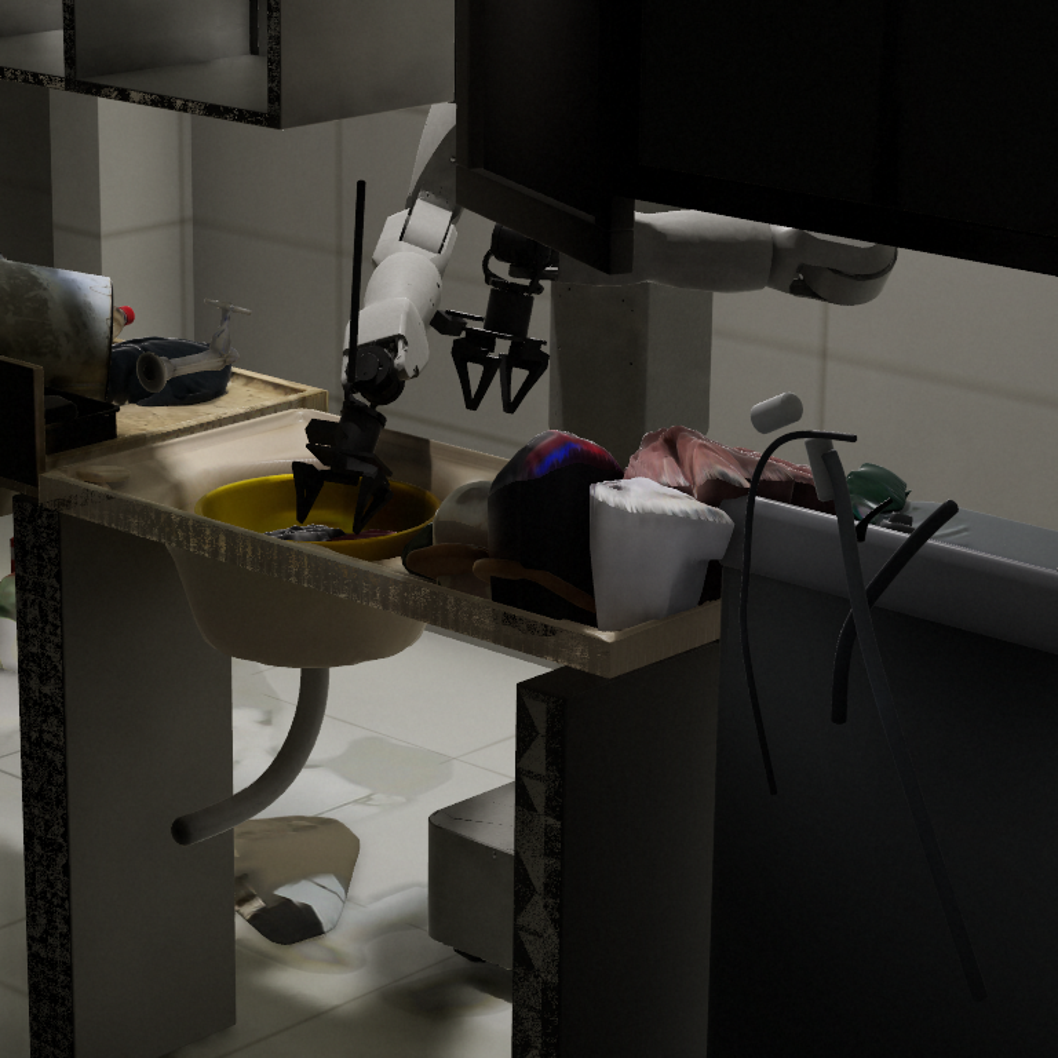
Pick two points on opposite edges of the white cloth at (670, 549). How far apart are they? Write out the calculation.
Physical size ≈ 16.4 cm
Edge pixels: (591, 558), (727, 544)
Size in the image = √((727 − 591)² + (558 − 544)²) = 137 px
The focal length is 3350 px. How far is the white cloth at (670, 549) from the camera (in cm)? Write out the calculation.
Depth = focal length × physical size ÷ size in the image = 3350 × 16.4 ÷ 137 = 401.0 cm
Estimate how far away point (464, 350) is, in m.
4.23
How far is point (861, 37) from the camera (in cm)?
342.5
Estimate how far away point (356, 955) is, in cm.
519.3
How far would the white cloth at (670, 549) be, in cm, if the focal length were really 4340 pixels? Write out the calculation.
Depth = focal length × physical size ÷ size in the image = 4340 × 16.4 ÷ 137 = 519.5 cm
